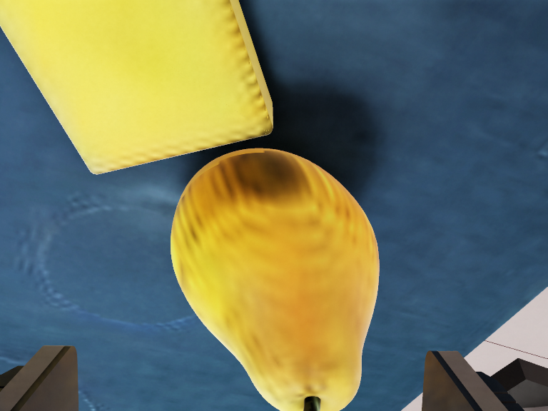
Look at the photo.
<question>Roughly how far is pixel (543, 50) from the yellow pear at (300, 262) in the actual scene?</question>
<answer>11.8cm</answer>
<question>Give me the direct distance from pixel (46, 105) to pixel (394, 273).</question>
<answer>17.7cm</answer>
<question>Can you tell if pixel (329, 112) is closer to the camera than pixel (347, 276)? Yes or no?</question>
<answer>no</answer>
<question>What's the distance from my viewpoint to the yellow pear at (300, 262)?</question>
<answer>18.2cm</answer>
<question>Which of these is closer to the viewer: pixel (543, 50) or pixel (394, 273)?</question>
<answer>pixel (543, 50)</answer>
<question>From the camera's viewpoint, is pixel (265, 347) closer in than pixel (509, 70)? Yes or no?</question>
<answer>yes</answer>
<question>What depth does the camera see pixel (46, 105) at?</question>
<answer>22.2cm</answer>
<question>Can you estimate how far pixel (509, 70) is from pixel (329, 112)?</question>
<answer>6.8cm</answer>
